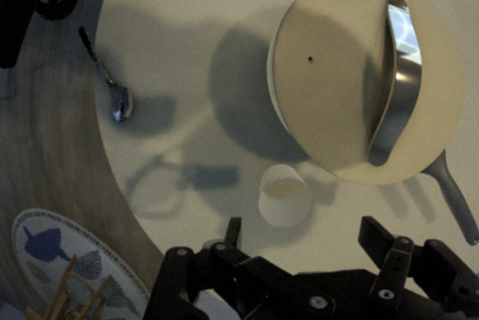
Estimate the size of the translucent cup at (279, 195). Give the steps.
Actual size ≈ 7.9 cm
Opposite edges: (262, 176), (303, 222)
Size in pixels = sqrt((303 - 262)^2 + (222 - 176)^2) = 62 px
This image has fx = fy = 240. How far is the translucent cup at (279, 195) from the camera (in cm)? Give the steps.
Distance = focal length * actual size / size in pixels = 240 * 7.9 / 62 = 30.6 cm
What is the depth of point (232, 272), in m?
0.096
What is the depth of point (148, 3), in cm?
22.1
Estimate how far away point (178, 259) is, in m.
0.099
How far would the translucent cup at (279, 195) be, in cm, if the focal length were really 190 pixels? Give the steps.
Distance = focal length * actual size / size in pixels = 190 * 7.9 / 62 = 24.2 cm
